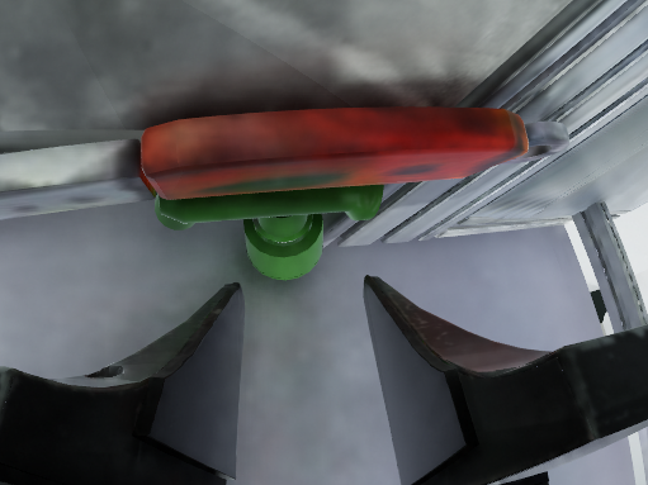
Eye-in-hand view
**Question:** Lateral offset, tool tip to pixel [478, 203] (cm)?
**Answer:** 9.7 cm right.

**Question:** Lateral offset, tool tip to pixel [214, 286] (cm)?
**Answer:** 3.6 cm left.

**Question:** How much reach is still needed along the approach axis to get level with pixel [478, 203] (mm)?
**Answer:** 60 mm.

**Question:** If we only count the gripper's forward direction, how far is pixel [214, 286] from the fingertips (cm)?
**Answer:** 1.6 cm.

